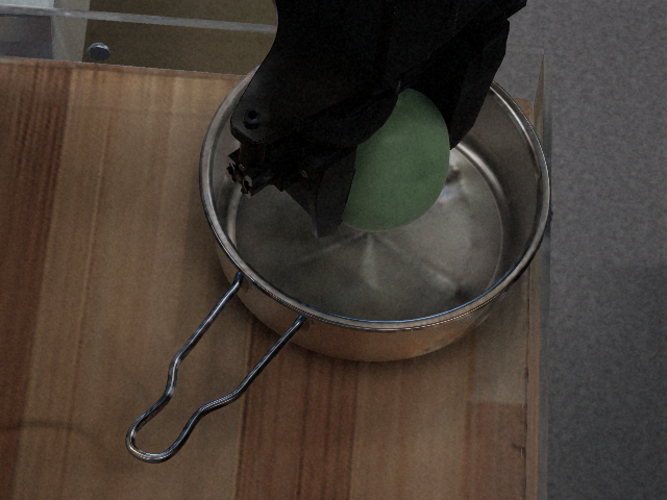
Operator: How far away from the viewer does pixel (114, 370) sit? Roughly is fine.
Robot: Approximately 73 centimeters
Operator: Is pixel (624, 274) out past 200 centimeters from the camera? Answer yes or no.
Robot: No
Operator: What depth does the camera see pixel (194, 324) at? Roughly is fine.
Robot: Approximately 74 centimeters
